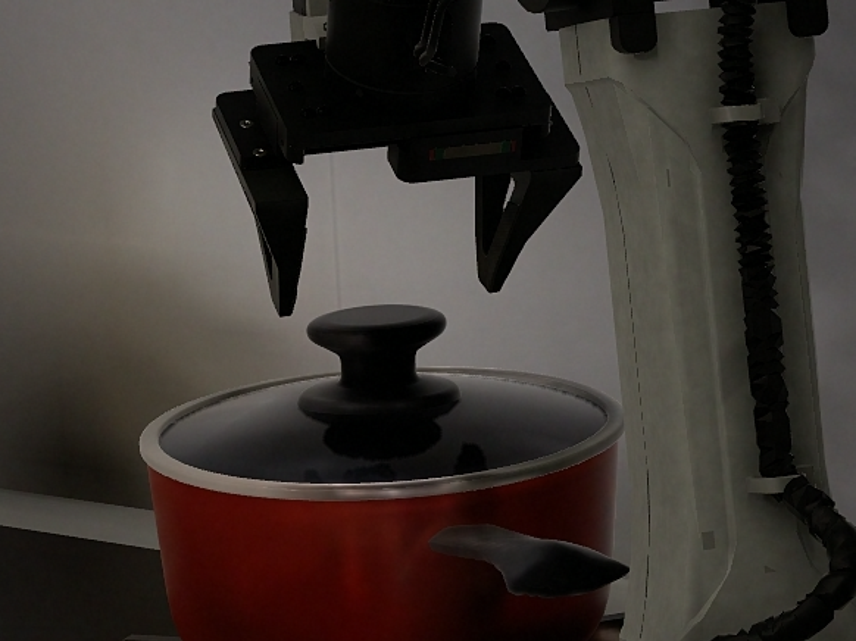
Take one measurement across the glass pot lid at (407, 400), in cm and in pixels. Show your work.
True size ~ 17.7 cm
Opposite edges: (172, 409), (607, 394)
Apparent size = sqrt((607 - 172)**2 + (409 - 394)**2) = 435 px
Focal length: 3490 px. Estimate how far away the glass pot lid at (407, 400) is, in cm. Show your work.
Depth = focal length * true size / apparent size = 3490 * 17.7 / 435 = 142.0 cm
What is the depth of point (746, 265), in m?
0.964
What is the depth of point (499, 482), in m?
1.304
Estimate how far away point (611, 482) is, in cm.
136.4
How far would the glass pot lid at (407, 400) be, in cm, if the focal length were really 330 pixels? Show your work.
Depth = focal length * true size / apparent size = 330 * 17.7 / 435 = 13.4 cm
